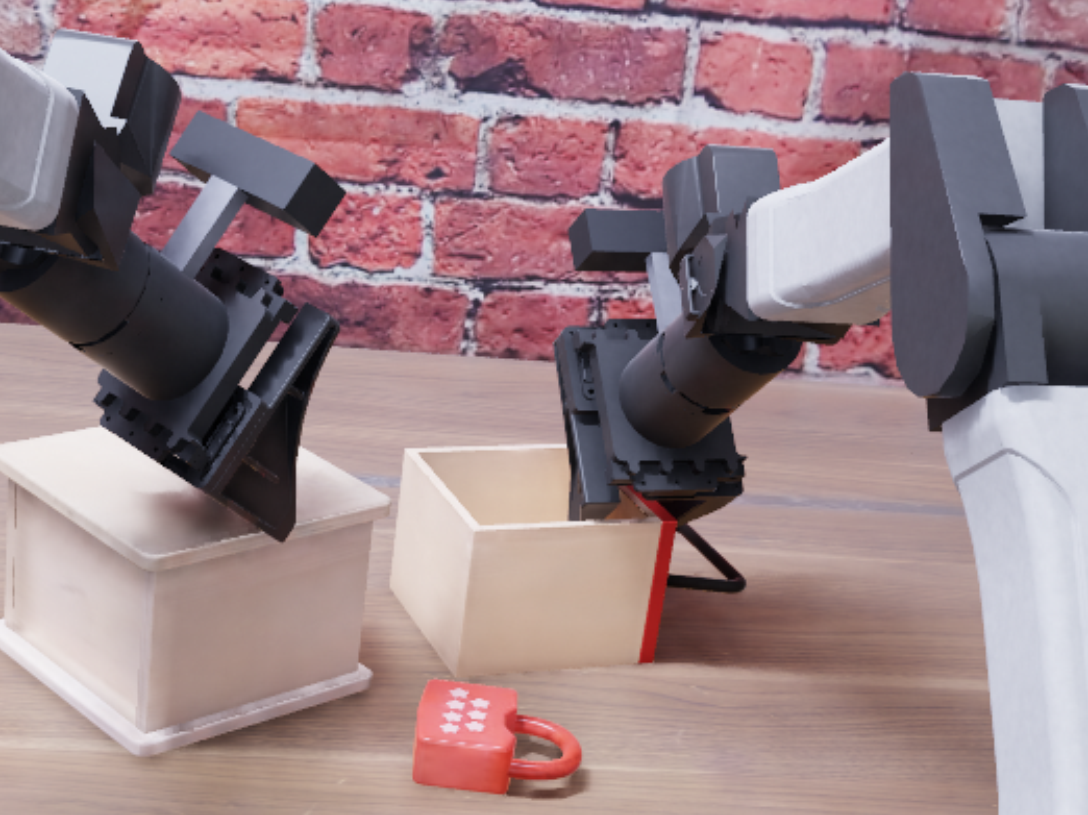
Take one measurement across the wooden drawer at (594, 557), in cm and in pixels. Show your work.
True size ≈ 19.4 cm
Edge pixels: (392, 563), (718, 554)
Size in pixels = sqrt((718 - 392)^2 + (563 - 554)^2) = 326 px
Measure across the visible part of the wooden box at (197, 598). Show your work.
True size ≈ 18.7 cm
Edge pixels: (6, 581), (362, 614)
Size in pixels = sqrt((362 - 6)^2 + (614 - 581)^2) = 358 px
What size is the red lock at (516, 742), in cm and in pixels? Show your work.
True size ≈ 8.6 cm
Edge pixels: (415, 730), (581, 750)
Size in pixels = sqrt((581 - 415)^2 + (750 - 730)^2) = 167 px
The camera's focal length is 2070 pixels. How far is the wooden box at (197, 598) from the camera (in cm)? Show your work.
Depth = focal length * true size / size in pixels = 2070 * 18.7 / 358 = 108.1 cm
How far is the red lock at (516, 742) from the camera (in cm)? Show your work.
Depth = focal length * true size / size in pixels = 2070 * 8.6 / 167 = 106.6 cm
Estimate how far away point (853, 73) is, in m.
1.58
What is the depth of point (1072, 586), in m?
0.70
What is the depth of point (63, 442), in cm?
107.6
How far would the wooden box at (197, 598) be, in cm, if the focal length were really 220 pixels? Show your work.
Depth = focal length * true size / size in pixels = 220 * 18.7 / 358 = 11.5 cm
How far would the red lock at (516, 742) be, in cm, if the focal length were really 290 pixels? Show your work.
Depth = focal length * true size / size in pixels = 290 * 8.6 / 167 = 14.9 cm
